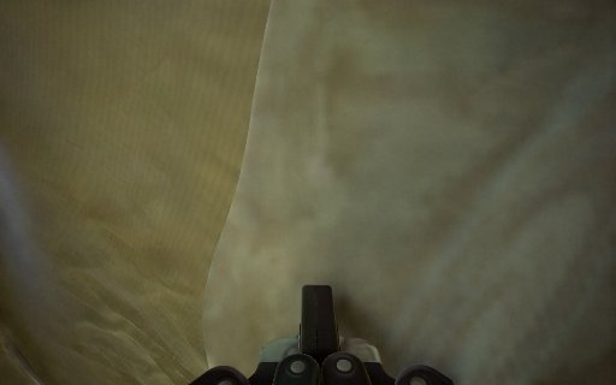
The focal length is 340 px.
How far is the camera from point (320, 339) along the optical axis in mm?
102

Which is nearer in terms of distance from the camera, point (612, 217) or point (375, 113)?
point (612, 217)

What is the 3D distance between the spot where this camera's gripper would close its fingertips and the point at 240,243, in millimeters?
69

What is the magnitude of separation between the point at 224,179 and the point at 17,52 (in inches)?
15.67

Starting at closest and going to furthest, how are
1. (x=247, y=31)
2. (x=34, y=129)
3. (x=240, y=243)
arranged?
(x=240, y=243) < (x=247, y=31) < (x=34, y=129)

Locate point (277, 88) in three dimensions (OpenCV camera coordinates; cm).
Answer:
(-1.3, -4.3, 13.8)

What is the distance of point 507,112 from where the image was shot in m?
0.080

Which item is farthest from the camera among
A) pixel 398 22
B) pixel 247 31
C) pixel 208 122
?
pixel 208 122

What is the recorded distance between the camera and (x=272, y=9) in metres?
0.151

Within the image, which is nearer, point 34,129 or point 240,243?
point 240,243

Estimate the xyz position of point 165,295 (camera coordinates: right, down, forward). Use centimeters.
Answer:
(-19.6, 14.1, 46.5)

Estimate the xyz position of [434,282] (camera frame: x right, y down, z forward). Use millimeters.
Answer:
(37, 26, 97)

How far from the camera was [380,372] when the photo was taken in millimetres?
95

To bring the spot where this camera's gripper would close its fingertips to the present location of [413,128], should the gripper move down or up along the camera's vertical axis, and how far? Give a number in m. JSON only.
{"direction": "up", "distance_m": 0.064}

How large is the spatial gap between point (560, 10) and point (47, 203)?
0.752 meters

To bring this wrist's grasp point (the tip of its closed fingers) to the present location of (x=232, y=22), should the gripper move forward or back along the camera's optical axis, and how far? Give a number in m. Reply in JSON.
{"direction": "forward", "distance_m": 0.117}

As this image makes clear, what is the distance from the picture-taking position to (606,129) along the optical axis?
6.5 centimetres

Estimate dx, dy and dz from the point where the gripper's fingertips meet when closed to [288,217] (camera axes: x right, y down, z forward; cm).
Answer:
(-1.2, -3.5, 1.1)

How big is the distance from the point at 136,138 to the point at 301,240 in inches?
12.48

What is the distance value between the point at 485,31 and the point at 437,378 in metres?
0.087

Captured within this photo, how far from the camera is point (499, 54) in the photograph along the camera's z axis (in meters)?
0.080

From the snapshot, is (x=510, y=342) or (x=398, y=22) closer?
(x=510, y=342)

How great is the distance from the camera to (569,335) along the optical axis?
0.207 feet

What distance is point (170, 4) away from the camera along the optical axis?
0.282 metres

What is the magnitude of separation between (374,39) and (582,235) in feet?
0.241

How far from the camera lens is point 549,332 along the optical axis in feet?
0.215

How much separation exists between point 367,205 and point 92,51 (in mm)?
404
